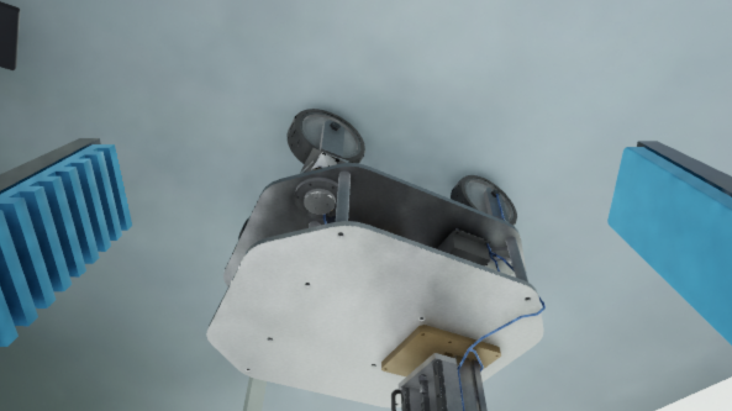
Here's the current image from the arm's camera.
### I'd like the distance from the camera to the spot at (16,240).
6.3 centimetres

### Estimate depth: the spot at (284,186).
85.5 centimetres

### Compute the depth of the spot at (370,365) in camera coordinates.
101.0 centimetres

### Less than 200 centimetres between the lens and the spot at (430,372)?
Yes

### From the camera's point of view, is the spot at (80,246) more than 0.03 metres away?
Yes

